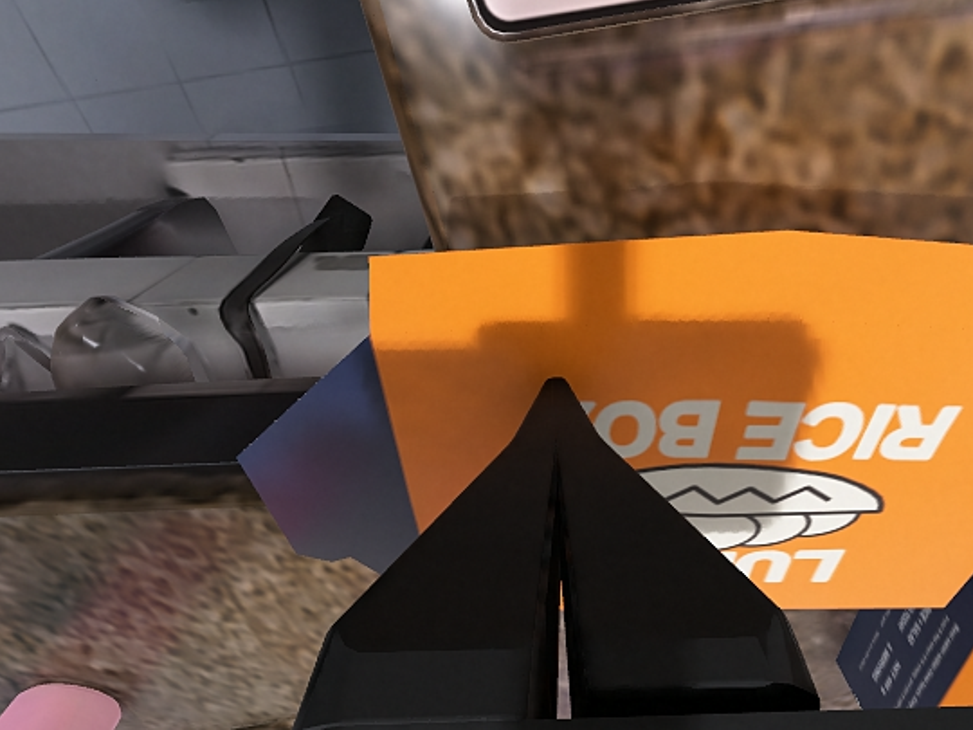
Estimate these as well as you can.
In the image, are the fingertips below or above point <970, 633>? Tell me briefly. In the image, the fingertips are above point <970, 633>.
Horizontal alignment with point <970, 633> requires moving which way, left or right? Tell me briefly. It's right for point <970, 633>.
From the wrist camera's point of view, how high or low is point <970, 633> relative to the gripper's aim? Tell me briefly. Shift 15cm down to line up.
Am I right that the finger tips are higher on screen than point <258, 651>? Yes.
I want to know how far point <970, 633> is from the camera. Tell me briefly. Its depth is about 21cm.
